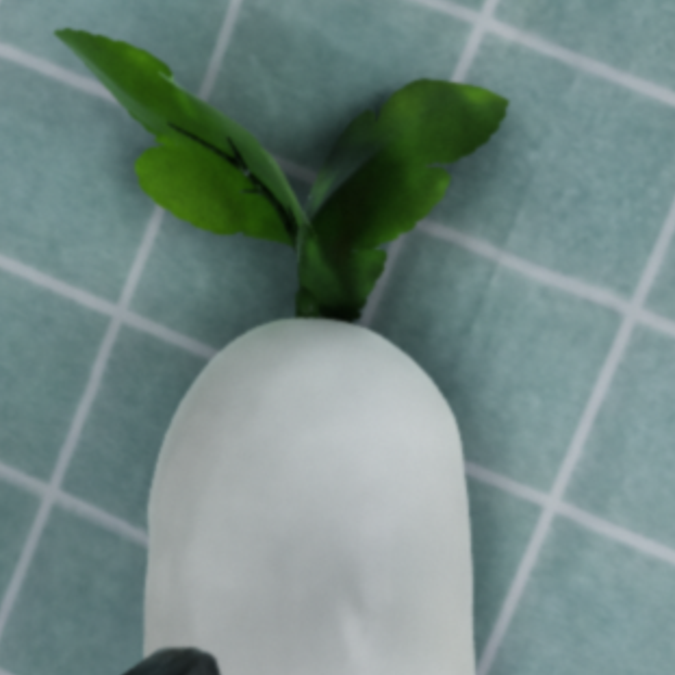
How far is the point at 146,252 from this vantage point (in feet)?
0.75

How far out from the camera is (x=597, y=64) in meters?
0.20

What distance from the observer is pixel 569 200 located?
0.666ft

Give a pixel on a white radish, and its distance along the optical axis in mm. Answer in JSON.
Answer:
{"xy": [300, 556], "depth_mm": 168}

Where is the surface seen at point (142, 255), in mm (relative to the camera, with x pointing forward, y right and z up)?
(230, -38, 16)

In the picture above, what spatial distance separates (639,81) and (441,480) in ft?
0.28

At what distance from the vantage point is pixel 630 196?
20.1 cm

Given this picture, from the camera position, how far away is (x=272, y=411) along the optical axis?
175 mm

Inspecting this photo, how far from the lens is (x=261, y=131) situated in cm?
22.4

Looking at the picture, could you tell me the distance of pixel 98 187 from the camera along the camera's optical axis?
0.23 m

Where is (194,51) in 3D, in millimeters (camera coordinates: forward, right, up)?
(228, -27, 56)

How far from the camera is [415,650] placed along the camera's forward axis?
6.76 inches

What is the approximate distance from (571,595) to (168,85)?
0.384ft
